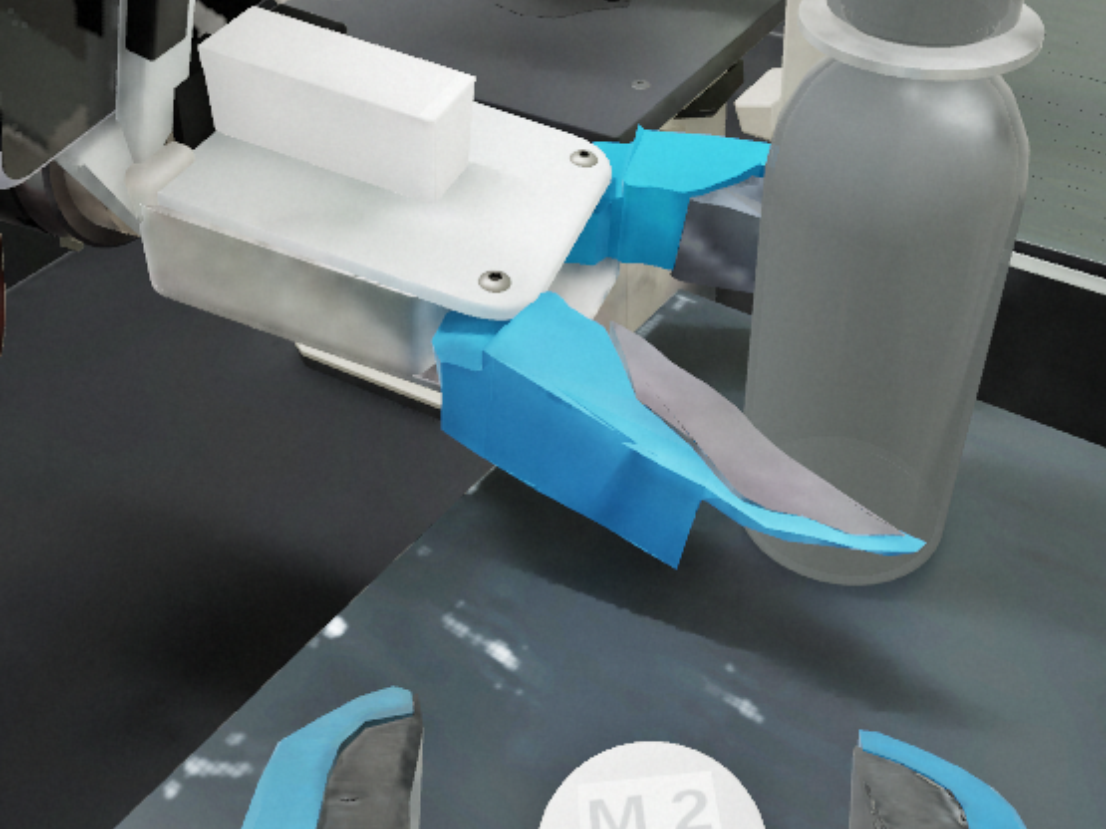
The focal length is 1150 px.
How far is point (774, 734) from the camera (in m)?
0.242
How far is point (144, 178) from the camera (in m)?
0.263
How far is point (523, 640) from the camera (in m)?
0.260
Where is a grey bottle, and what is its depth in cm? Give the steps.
Position in the image: (857, 210)
Edge pixels: (763, 194), (1018, 230)
Span in pixels = sqrt((1018 - 763)**2 + (230 - 194)**2) = 258 px
Actual span ~ 4.9 cm
Depth = focal length * actual span / span in pixels = 1150 * 4.9 / 258 = 21.8 cm
